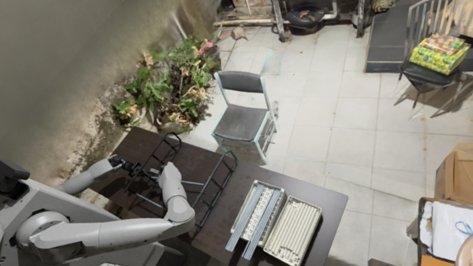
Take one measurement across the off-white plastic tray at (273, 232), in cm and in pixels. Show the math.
True size ≈ 19.0 cm
Opposite edges: (276, 223), (310, 238)
Size in the image = sqrt((310 - 276)^2 + (238 - 223)^2) = 37 px
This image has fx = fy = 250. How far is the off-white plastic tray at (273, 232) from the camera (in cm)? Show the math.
Depth = focal length * true size / size in the image = 250 * 19.0 / 37 = 128.4 cm
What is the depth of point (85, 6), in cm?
204.1
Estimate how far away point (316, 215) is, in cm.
124.5
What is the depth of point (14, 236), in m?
0.879
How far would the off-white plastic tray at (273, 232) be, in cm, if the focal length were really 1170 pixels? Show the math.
Depth = focal length * true size / size in the image = 1170 * 19.0 / 37 = 600.8 cm
